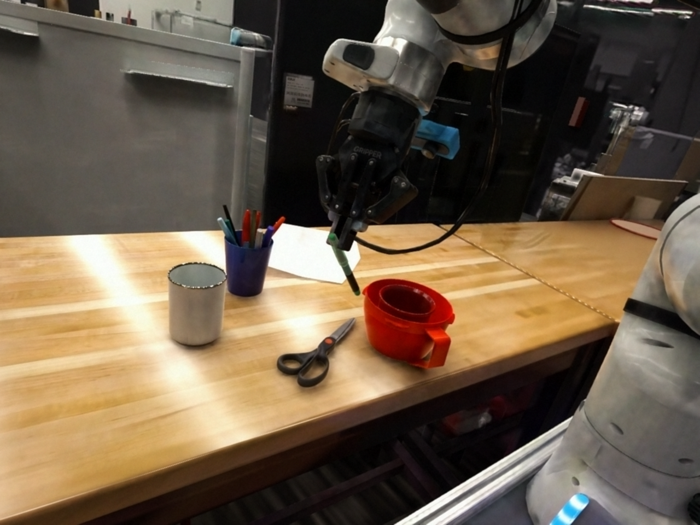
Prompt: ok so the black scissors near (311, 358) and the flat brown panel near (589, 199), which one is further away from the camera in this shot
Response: The flat brown panel

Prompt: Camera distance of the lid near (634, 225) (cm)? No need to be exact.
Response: Approx. 187 centimeters

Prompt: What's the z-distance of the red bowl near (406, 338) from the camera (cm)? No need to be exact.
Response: Approx. 59 centimeters

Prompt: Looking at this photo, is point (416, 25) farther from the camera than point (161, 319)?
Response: Nope

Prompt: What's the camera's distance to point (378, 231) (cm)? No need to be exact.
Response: Approx. 117 centimeters

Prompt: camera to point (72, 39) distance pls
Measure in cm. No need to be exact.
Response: Approx. 152 centimeters

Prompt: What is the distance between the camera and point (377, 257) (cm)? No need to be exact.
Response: Approx. 99 centimeters

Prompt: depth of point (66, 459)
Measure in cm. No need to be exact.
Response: Approx. 39 centimeters

